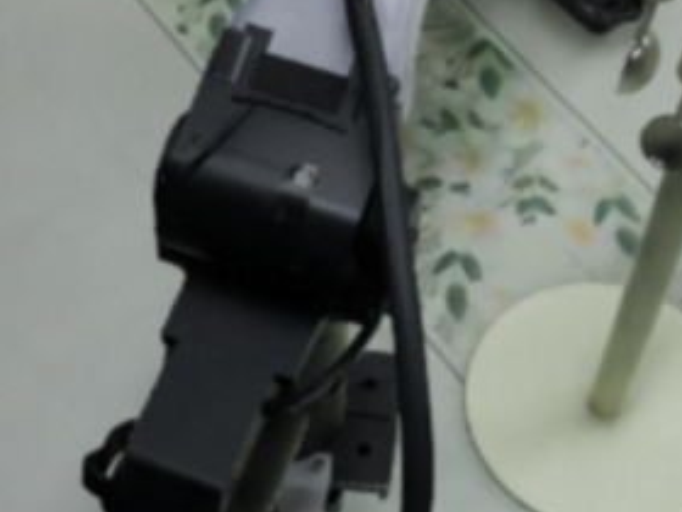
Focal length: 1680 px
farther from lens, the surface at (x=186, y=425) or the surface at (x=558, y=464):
the surface at (x=558, y=464)
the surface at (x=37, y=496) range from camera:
33 inches
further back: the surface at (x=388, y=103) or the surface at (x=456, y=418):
the surface at (x=456, y=418)
